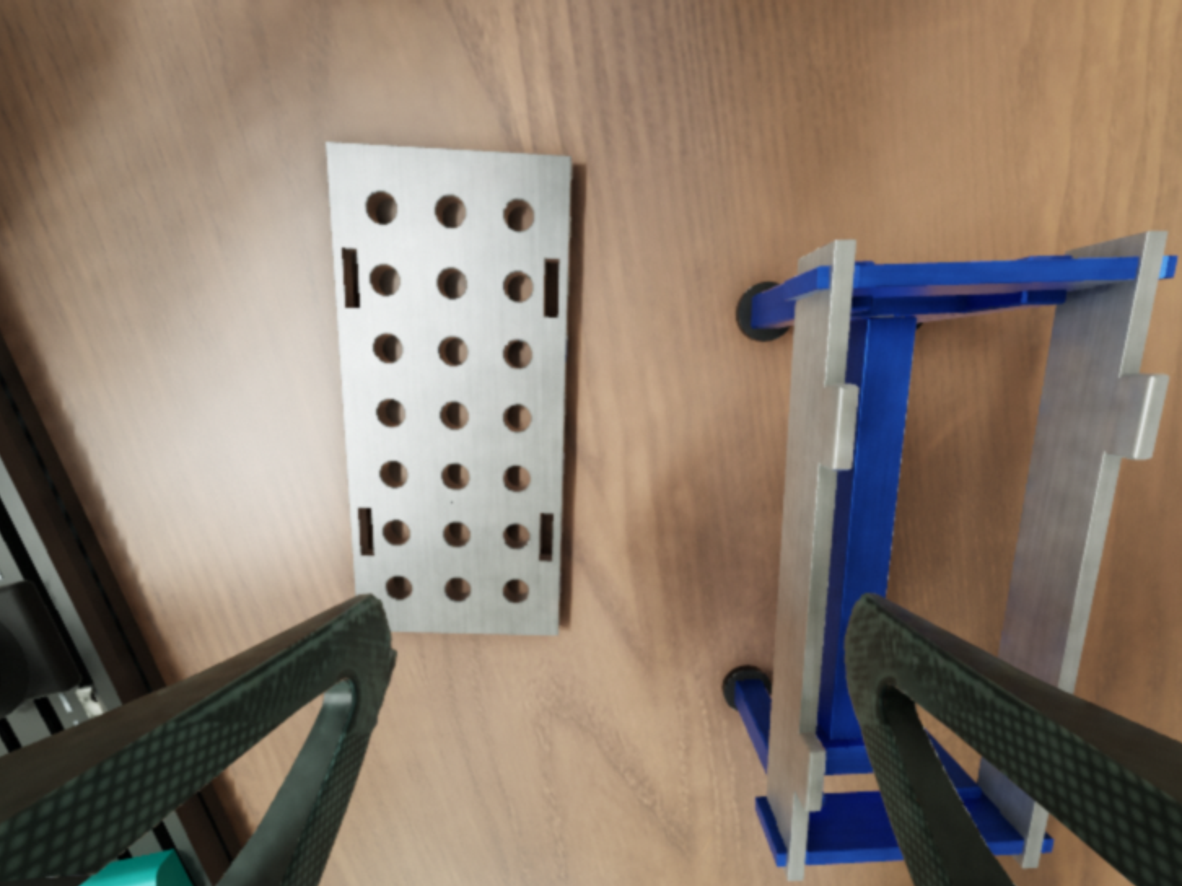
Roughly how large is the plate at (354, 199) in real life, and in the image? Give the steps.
Physical span ≈ 18.4 cm
Edges: (437, 633), (449, 148)
Span in pixels = √((449 − 437)² + (633 − 148)²) = 485 px
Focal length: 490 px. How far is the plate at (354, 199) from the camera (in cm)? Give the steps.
Distance from the camera = focal length × physical span / span in pixels = 490 × 18.4 / 485 = 18.6 cm
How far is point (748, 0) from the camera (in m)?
0.168
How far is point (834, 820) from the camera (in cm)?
15.5
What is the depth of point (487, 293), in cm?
17.8
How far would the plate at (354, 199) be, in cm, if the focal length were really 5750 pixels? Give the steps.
Distance from the camera = focal length × physical span / span in pixels = 5750 × 18.4 / 485 = 218.1 cm
